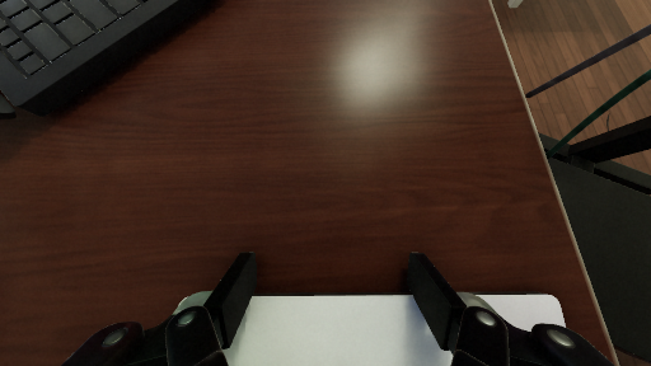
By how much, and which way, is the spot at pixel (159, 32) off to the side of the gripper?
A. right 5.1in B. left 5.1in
B.
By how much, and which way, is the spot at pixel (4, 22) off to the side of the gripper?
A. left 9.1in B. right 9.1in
A.
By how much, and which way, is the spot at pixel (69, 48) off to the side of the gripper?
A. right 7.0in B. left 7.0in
B.
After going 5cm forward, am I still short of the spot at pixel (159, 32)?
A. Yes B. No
A.
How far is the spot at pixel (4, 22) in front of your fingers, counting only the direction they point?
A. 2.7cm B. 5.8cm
B.
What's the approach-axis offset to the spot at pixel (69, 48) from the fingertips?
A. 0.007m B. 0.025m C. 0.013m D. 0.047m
D.
